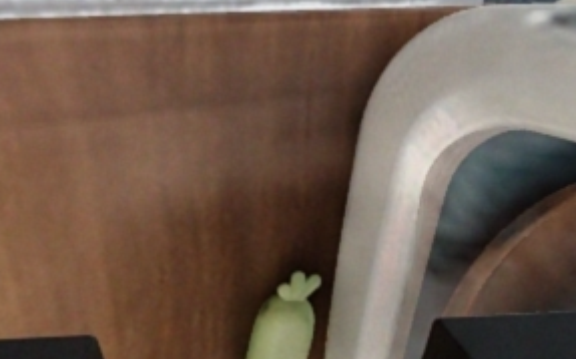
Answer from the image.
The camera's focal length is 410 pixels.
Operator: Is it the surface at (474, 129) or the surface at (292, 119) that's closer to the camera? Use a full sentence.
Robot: Between the surface at (474, 129) and the surface at (292, 119), the lens is nearest to the surface at (474, 129).
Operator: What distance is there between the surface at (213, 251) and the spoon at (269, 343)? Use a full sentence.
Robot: The distance of the surface at (213, 251) from the spoon at (269, 343) is about 3.8 cm.
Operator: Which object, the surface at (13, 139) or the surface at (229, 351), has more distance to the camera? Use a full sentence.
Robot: Seen from the camera, of the surface at (13, 139) and the surface at (229, 351) the further one is the surface at (229, 351).
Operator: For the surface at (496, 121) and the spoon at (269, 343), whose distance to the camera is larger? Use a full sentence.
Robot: Between the surface at (496, 121) and the spoon at (269, 343), the more distant from the lens is the spoon at (269, 343).
